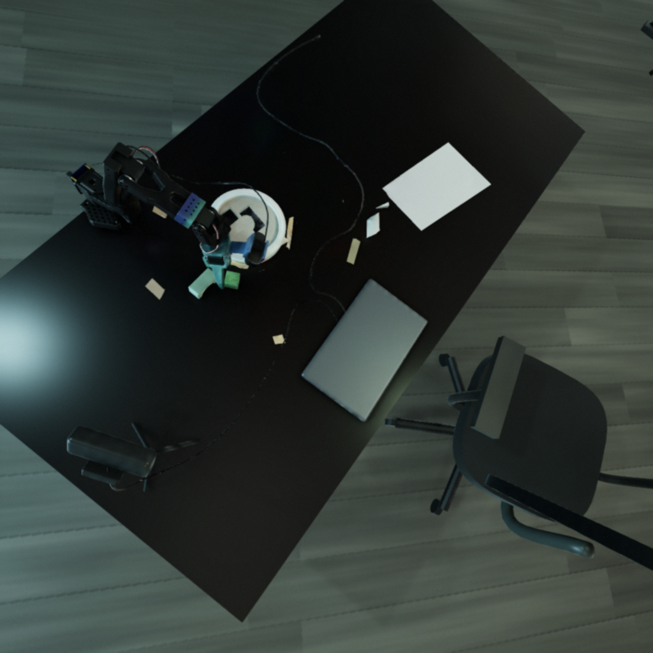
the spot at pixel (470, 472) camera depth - 1.23 metres
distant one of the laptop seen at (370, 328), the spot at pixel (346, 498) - the spot at pixel (346, 498)
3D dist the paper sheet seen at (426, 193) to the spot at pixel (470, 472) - 0.81 metres
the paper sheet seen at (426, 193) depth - 1.11 metres
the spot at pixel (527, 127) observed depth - 1.25 metres
